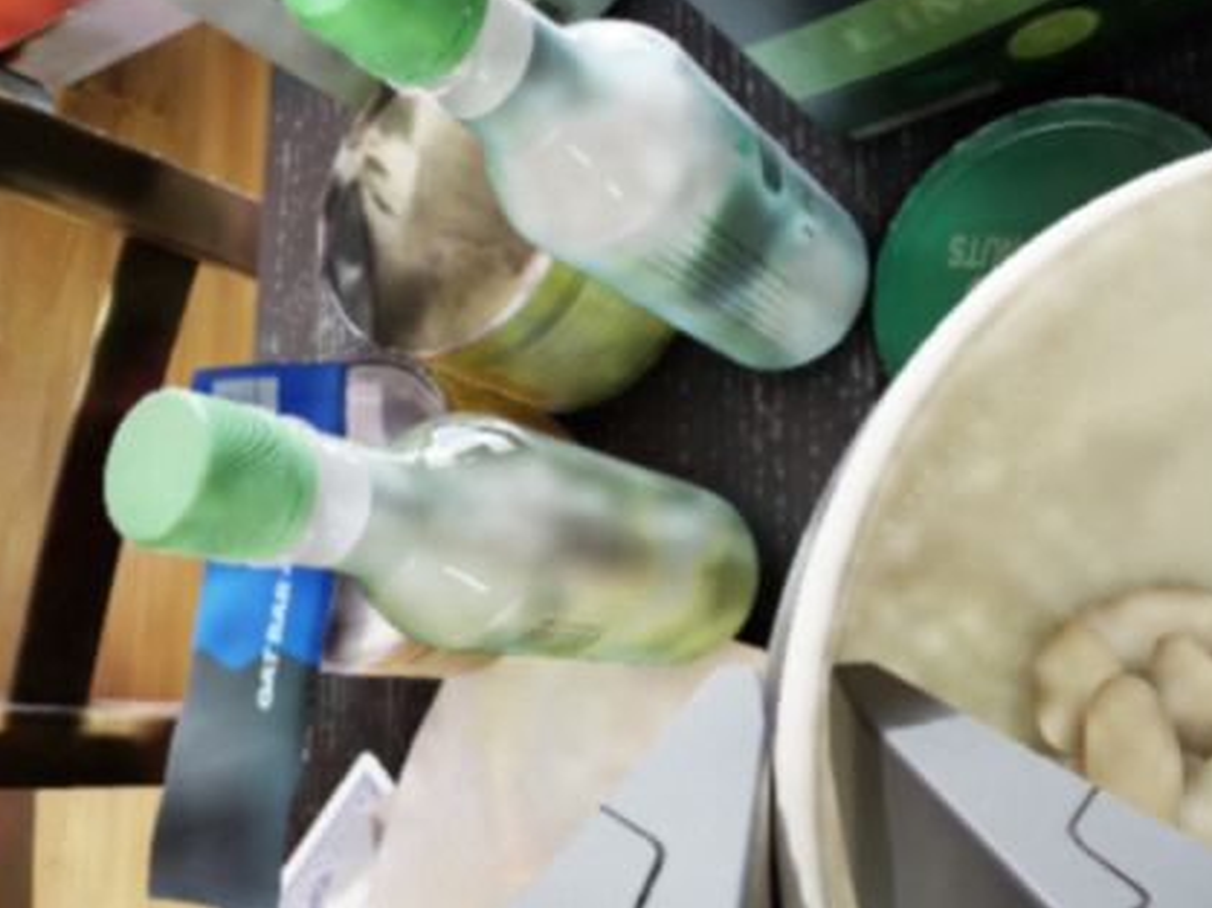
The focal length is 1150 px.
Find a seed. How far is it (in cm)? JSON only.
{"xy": [1085, 662], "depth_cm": 14.3}
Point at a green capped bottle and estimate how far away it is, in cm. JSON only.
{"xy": [511, 564], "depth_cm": 21.4}
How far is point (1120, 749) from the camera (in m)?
0.14
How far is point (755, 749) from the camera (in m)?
0.09
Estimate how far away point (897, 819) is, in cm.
8.4
